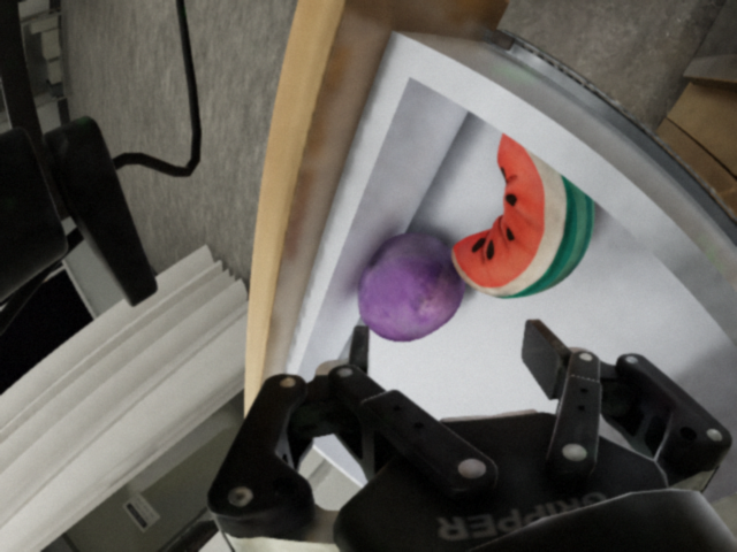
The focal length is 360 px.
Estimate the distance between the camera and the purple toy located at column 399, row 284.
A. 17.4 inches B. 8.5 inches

B

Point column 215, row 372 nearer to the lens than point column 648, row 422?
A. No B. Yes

A

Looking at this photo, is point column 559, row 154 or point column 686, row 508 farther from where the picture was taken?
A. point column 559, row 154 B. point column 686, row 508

A

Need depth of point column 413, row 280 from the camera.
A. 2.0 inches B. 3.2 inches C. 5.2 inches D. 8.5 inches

D

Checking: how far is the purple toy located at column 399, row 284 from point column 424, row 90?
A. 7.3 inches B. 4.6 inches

B

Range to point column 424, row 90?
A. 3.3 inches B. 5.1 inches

B

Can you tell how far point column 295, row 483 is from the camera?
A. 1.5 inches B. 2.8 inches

B

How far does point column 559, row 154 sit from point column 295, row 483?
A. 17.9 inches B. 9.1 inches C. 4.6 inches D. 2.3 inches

C

